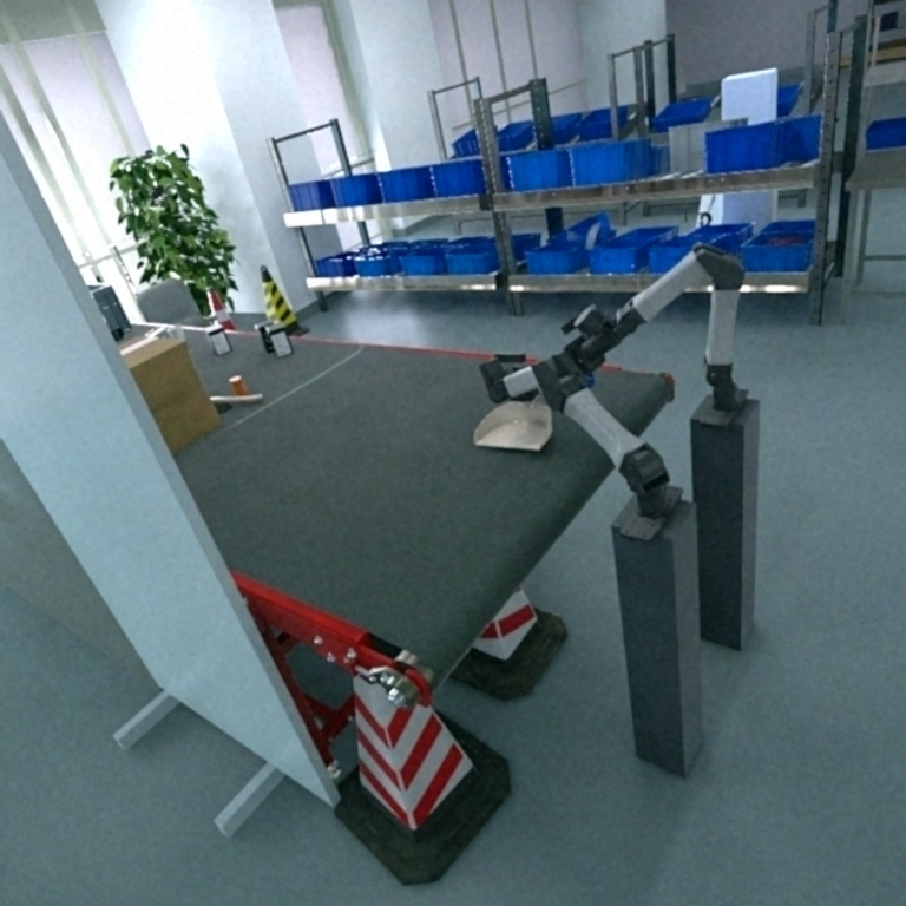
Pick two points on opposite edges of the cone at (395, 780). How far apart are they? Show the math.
Physical span ~ 42.8 cm
Endpoints: (351, 833), (448, 717)
Span in the image = sqrt((448 - 351)**2 + (833 - 717)**2) = 151 px
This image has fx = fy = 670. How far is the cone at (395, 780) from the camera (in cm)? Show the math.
Distance = focal length * physical span / span in the image = 670 * 42.8 / 151 = 189.9 cm
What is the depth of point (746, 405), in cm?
180.2
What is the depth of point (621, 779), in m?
1.870
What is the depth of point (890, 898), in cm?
150.8
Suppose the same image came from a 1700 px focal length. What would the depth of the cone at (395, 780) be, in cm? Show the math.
Distance = focal length * physical span / span in the image = 1700 * 42.8 / 151 = 481.9 cm
